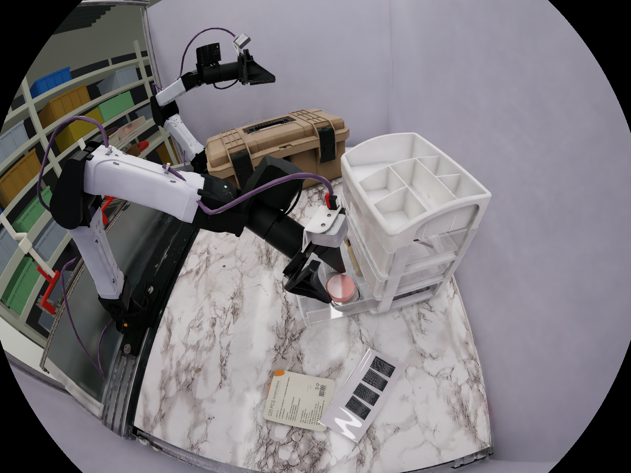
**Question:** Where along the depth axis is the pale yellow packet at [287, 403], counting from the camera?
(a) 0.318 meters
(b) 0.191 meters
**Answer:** a

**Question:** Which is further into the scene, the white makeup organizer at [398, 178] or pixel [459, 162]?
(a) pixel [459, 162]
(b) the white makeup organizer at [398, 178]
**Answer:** a

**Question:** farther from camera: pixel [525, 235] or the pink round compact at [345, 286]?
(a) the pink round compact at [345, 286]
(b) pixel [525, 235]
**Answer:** a

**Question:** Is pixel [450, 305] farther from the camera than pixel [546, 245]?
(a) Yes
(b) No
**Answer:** a

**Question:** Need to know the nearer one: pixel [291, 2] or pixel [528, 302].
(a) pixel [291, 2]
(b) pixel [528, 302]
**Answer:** b

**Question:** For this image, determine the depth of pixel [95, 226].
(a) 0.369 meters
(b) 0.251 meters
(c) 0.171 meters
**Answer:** b

